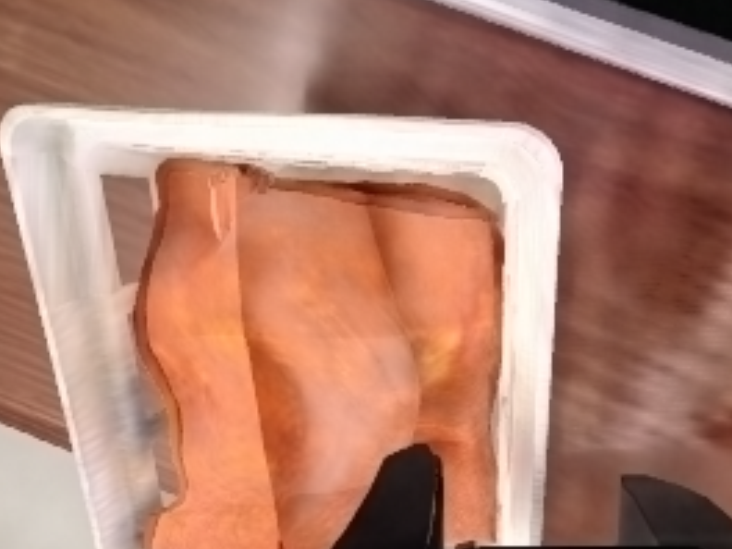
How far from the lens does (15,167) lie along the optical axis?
0.149 m

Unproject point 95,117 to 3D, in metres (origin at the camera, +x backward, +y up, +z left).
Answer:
(-0.139, 0.026, 0.045)

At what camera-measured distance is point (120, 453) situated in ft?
0.580

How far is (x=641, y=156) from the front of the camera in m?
0.170

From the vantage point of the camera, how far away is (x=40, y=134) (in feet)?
0.498

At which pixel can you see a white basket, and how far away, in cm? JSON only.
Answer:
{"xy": [400, 151], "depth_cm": 13.1}

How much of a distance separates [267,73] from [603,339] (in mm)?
107

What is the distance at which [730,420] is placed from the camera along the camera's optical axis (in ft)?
0.590

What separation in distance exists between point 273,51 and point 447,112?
0.046 meters

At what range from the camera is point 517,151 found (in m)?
0.124

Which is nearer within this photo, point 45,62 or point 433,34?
point 433,34

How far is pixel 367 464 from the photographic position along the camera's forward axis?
17.2 centimetres

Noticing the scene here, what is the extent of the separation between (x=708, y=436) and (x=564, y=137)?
0.283 feet

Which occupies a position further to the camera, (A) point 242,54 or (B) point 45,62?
(B) point 45,62

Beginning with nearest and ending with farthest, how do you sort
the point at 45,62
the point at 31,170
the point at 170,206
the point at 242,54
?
the point at 31,170 → the point at 170,206 → the point at 242,54 → the point at 45,62

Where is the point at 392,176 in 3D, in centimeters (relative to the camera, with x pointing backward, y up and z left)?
(-19.1, 2.4, -0.7)

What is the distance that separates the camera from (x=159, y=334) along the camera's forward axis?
0.171 m

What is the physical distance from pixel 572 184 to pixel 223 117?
0.283 feet
